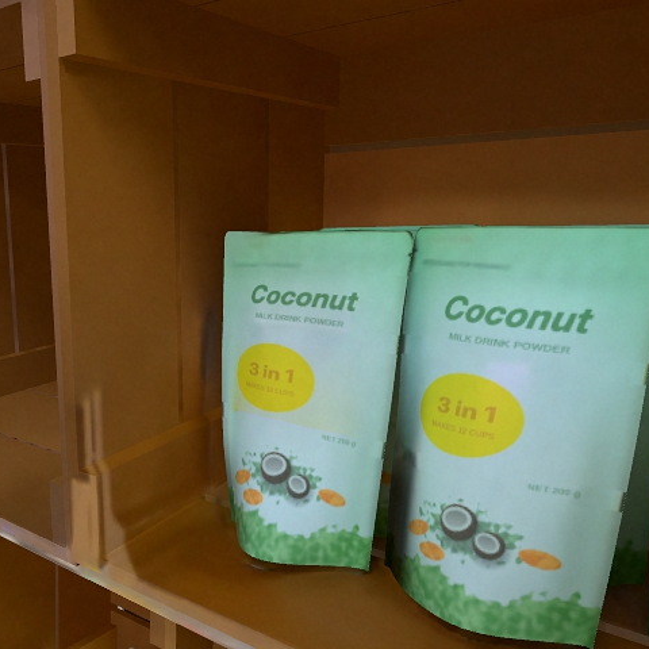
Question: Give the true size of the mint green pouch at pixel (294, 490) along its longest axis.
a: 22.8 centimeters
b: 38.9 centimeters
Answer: a

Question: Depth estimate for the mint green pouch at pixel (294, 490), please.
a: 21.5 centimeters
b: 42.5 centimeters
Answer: b

